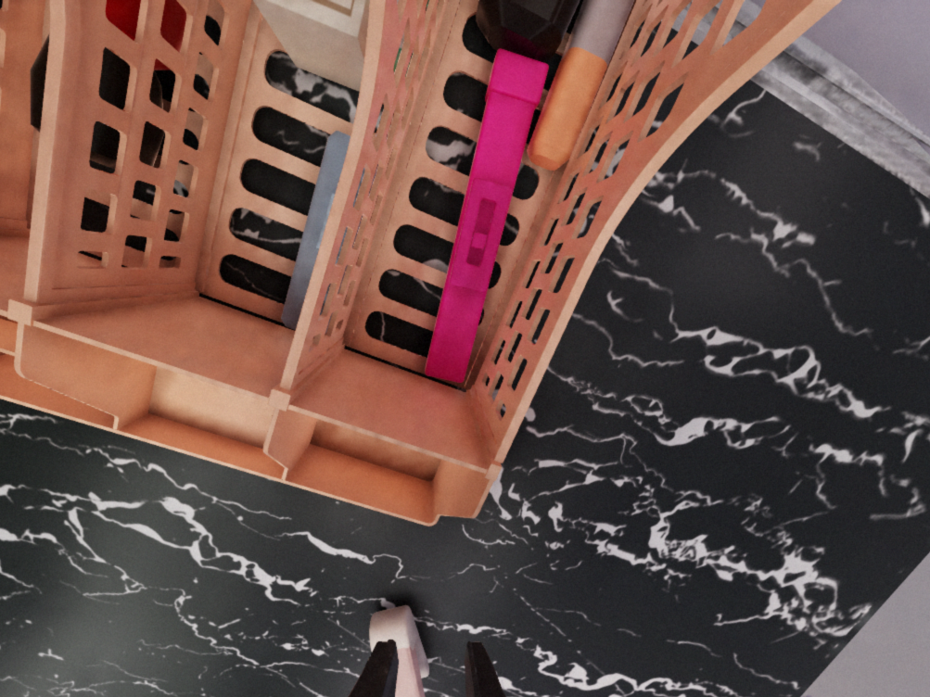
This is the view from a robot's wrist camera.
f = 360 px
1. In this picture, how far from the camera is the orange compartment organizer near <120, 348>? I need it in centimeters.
around 11.6 centimeters
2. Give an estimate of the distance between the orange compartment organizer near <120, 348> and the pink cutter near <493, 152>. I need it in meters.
around 0.166 meters
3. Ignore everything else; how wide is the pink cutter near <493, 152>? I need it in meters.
around 0.022 meters
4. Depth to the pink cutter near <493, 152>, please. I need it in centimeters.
around 17.0 centimeters
